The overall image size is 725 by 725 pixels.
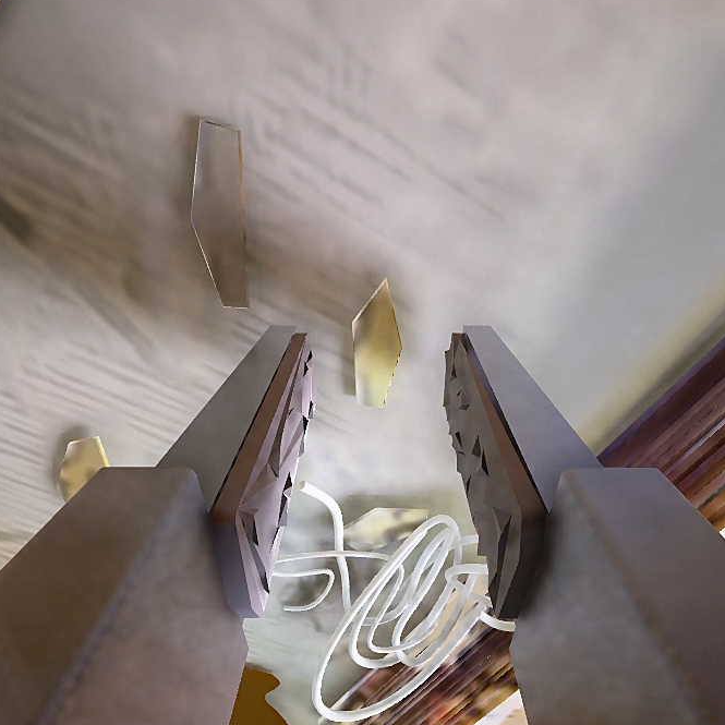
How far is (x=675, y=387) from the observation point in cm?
7.6

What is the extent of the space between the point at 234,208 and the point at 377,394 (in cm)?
4.1

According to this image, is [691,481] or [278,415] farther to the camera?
[691,481]

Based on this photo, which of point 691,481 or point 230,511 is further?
point 691,481

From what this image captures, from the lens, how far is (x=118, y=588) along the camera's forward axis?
0.02 meters

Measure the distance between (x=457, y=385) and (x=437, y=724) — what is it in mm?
116

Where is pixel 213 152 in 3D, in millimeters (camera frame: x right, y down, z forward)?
(-22, -31, 63)

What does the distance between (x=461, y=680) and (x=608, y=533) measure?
0.373 feet

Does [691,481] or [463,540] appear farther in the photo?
[463,540]

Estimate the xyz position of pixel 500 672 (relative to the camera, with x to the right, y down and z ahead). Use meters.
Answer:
(0.035, 0.078, 0.097)

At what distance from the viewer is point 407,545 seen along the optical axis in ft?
0.30

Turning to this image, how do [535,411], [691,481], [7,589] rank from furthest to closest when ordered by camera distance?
1. [691,481]
2. [535,411]
3. [7,589]

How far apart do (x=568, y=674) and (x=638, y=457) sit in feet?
0.22

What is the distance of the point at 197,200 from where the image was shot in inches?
2.61

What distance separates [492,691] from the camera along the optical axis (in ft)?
0.31

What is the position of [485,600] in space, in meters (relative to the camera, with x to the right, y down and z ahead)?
(0.030, 0.057, 0.094)

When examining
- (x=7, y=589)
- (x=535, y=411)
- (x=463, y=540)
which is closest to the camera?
(x=7, y=589)

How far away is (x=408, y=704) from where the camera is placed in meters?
0.12

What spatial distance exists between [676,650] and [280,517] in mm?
37

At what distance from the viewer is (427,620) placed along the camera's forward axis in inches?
3.94

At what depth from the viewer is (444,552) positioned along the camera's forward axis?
0.09 m

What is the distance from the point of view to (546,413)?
4.4 centimetres
